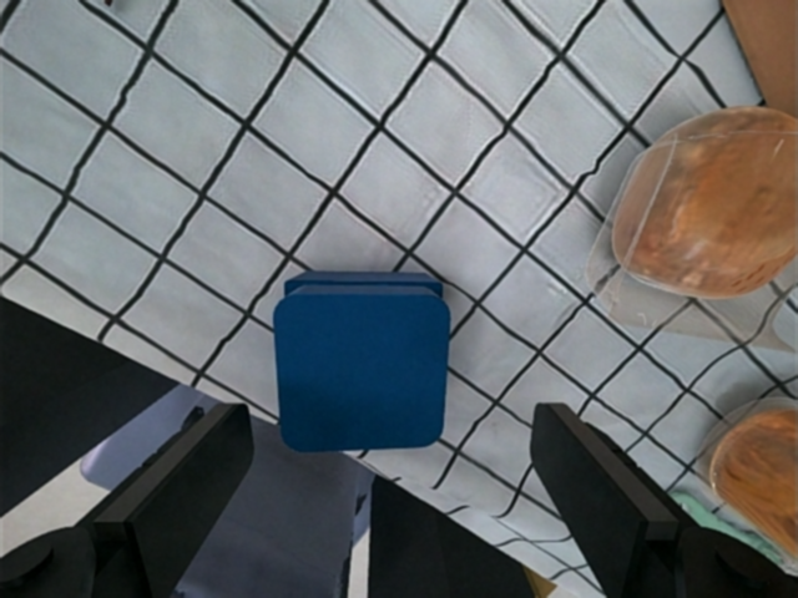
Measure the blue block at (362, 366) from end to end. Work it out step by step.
True span: about 7.1 cm
Endpoints: (362, 271), (362, 449)
Apparent span = 449 - 271 = 178 px
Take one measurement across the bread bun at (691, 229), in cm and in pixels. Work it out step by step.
True span: about 8.8 cm
Endpoints: (690, 336), (694, 118)
Apparent span = sqrt((694 - 690)^2 + (336 - 118)^2) = 218 px
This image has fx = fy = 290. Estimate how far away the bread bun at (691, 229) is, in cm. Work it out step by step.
Depth = focal length * true span / apparent span = 290 * 8.8 / 218 = 11.7 cm
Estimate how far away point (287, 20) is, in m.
0.125
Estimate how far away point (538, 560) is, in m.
0.213
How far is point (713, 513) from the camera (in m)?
0.205
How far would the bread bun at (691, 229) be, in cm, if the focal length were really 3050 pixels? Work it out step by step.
Depth = focal length * true span / apparent span = 3050 * 8.8 / 218 = 123.1 cm
